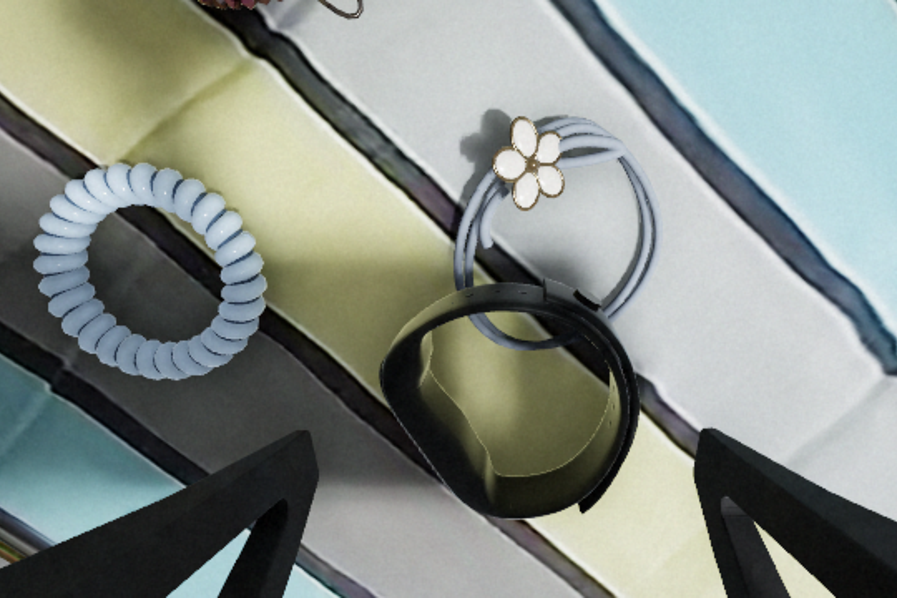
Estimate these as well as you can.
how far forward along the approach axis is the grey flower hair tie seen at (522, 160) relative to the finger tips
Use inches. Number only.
0.7
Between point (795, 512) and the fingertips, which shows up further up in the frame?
the fingertips
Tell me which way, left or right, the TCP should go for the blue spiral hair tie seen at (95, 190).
left
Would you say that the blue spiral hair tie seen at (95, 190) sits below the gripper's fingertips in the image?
no
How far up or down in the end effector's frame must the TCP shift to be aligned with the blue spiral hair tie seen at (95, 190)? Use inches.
up by 2.2
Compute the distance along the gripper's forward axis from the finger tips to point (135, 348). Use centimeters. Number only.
1.8
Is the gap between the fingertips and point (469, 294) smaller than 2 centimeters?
no
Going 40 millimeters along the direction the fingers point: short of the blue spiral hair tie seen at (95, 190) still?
no
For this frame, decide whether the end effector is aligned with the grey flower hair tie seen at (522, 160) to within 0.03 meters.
no
